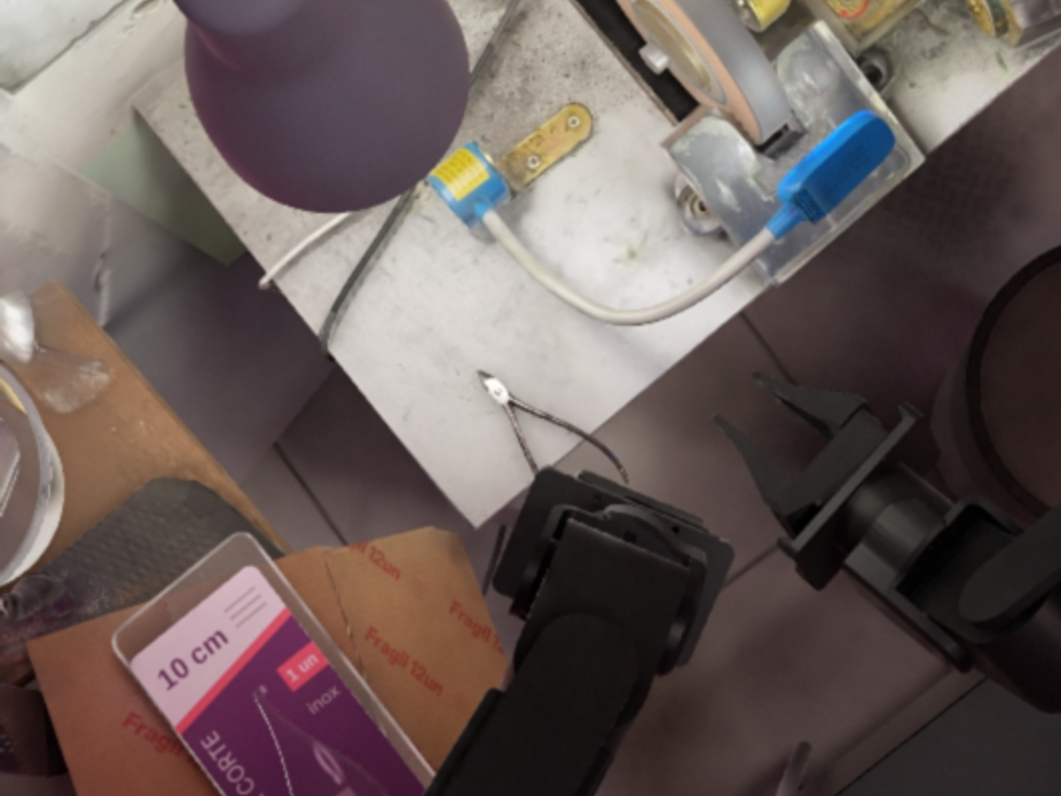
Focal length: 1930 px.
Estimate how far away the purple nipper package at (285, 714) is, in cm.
100.7
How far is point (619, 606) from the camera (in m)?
0.804
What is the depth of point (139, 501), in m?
1.144
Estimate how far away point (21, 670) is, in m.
1.141
